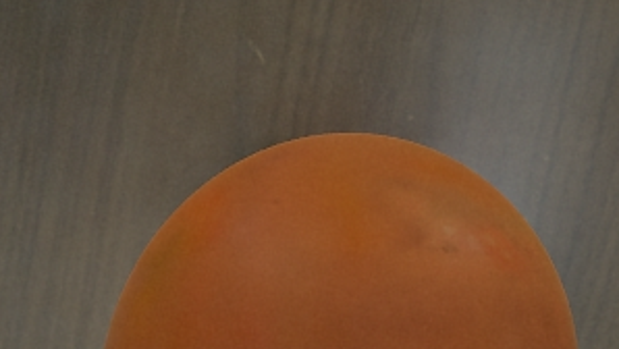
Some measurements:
Work out how far the point at column 468, row 237 is from the camera's viewpoint. [inches] Roughly is fine. Just the number.
Answer:
3
What is the distance between the camera and the point at column 331, row 23? [inches] Roughly is fine. Just the number.
Answer:
7
Let me know the depth of the point at column 310, row 109. [inches] Roughly is fine. Just the number.
Answer:
8
